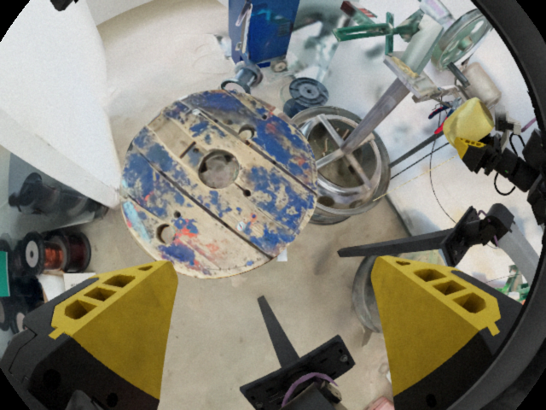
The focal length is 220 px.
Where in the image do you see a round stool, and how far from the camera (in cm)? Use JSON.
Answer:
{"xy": [182, 171], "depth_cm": 42.0}

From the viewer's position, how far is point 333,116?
3.564ft

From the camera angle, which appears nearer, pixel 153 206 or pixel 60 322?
pixel 60 322

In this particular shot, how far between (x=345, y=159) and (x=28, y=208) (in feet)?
5.71

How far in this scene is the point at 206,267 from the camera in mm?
384

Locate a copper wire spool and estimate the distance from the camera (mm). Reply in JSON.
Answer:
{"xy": [52, 257], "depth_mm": 701}

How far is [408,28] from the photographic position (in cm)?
37.5

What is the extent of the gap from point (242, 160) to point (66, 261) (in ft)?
3.92

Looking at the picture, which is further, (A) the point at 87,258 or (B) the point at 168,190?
(A) the point at 87,258

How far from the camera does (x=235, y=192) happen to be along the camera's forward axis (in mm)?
427

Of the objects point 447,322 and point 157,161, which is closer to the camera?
point 447,322

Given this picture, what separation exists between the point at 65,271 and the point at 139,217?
1.02m

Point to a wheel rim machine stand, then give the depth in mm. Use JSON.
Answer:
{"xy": [366, 153], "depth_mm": 1257}

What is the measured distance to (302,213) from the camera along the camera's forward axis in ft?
1.44

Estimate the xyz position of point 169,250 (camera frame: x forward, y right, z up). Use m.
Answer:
(0.379, -0.197, -0.087)

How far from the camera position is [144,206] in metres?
0.39

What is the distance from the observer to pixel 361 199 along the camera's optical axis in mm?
1032

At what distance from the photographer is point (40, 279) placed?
1.974ft

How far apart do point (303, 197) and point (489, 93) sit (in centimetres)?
72.5

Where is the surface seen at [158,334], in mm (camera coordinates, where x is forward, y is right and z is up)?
(72, -48, -54)
